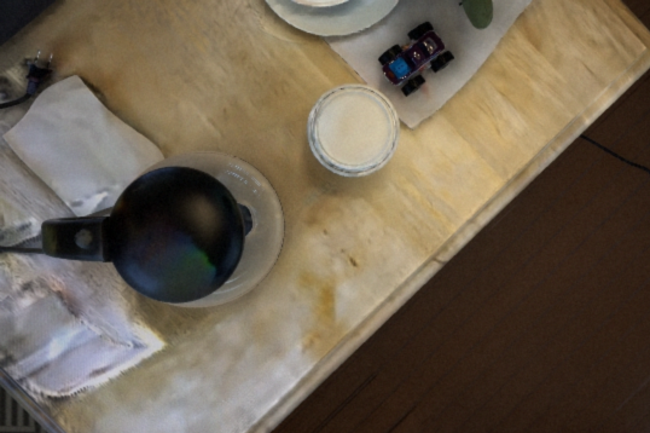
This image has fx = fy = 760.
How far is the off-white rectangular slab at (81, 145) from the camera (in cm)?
80.0
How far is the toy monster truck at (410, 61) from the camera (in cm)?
81.8
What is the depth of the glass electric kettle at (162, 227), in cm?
67.2
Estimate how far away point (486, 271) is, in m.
1.76
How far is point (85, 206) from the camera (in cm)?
81.1
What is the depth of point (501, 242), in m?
1.76
